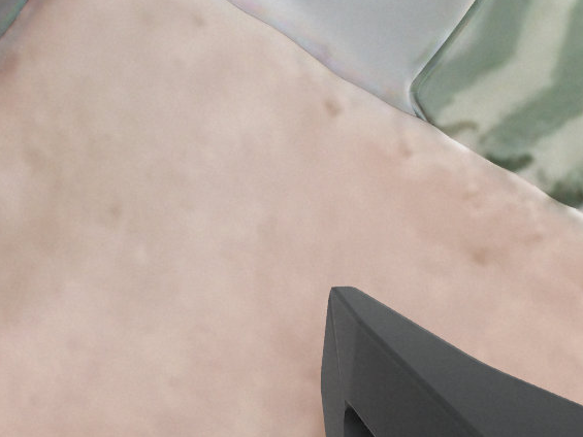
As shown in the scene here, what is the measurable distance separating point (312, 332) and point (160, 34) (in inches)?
2.32

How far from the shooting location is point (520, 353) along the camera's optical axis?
0.696 feet

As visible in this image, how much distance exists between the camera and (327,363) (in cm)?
12.9

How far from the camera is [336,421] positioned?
123mm

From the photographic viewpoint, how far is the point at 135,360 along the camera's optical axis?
0.20 meters

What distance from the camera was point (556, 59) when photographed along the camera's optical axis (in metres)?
0.21

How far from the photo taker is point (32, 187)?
0.616 ft

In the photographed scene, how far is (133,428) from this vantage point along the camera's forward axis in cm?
19.6

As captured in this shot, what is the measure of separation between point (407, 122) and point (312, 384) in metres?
0.05

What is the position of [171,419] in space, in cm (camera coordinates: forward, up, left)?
(19.8, -3.6, 2.1)

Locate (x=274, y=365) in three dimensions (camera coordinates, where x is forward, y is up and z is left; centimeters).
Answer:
(20.1, -2.6, 0.3)

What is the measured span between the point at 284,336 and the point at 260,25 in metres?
0.06

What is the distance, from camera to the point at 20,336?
0.623ft

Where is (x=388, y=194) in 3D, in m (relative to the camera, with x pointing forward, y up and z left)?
(0.203, 0.004, -0.017)

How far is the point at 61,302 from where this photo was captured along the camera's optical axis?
0.626 ft
